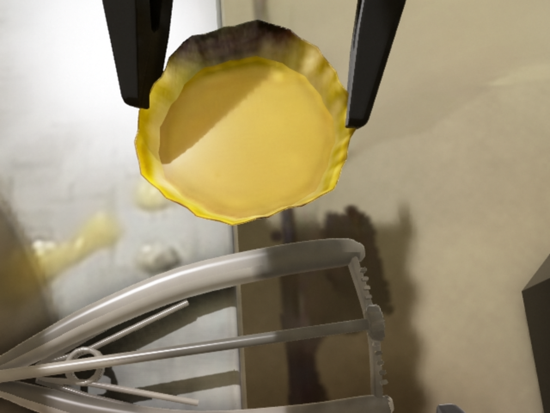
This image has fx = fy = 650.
The point at (205, 88), left of the hand or right of it? left
Report the horizontal and vertical correction that brings the gripper in line with the point at (329, 84). In inches, please. Digits only. Positive means right and down. 0.4, -1.8
Determine whether the gripper is lined up with the silver metal batter scoop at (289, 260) to a tolerance of 0.5 in. no
Tell me whether the point at (210, 76) is left or right of the end effector. left
fingertips to the filled baking cup under 1 in? no
